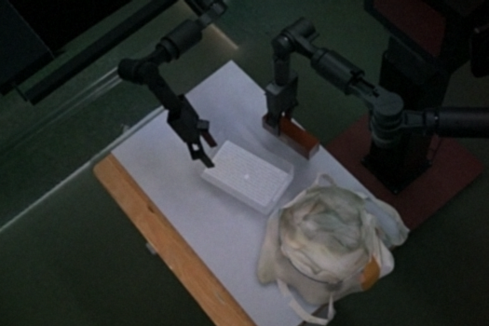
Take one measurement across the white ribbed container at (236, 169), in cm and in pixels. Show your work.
Actual span ≈ 16.6 cm
Edges: (231, 194), (259, 146)
Span in pixels = √((259 - 231)² + (194 - 146)²) = 56 px
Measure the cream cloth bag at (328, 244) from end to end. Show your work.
Actual span ≈ 38.9 cm
Edges: (280, 289), (378, 199)
Span in pixels = √((378 - 280)² + (289 - 199)²) = 133 px
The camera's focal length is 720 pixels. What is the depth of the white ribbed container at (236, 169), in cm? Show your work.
Depth = focal length × actual span / span in pixels = 720 × 16.6 / 56 = 213.4 cm
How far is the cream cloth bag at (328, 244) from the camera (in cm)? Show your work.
Depth = focal length × actual span / span in pixels = 720 × 38.9 / 133 = 210.6 cm
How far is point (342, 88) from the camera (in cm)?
170.8
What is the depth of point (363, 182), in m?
2.76
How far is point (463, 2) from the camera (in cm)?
168.2
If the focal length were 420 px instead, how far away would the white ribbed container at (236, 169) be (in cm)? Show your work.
Depth = focal length × actual span / span in pixels = 420 × 16.6 / 56 = 124.5 cm
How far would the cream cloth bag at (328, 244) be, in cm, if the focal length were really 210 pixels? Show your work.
Depth = focal length × actual span / span in pixels = 210 × 38.9 / 133 = 61.4 cm
